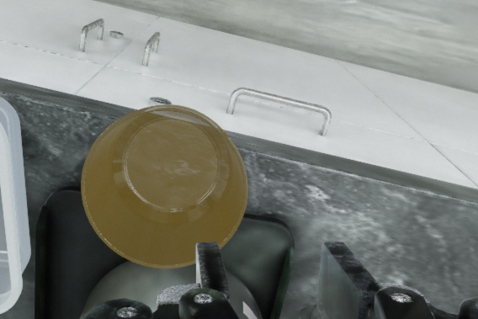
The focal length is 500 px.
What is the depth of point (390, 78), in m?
1.025
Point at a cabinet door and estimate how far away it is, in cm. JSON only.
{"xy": [225, 56], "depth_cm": 82.1}
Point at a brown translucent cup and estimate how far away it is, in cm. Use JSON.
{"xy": [151, 175], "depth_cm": 40.4}
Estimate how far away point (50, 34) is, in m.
0.672
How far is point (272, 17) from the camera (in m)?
1.170
